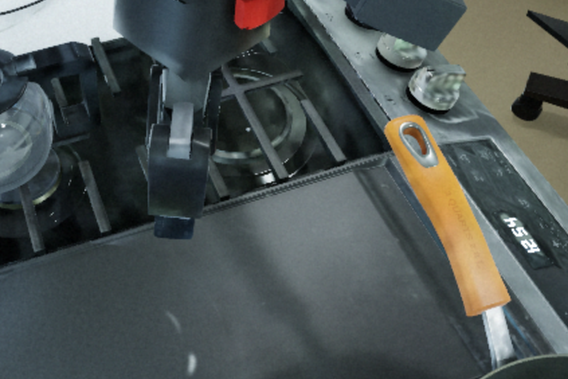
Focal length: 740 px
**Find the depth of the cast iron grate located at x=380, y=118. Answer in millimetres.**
734

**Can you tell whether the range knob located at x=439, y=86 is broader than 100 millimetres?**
No.

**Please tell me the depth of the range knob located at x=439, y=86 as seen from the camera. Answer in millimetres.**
774

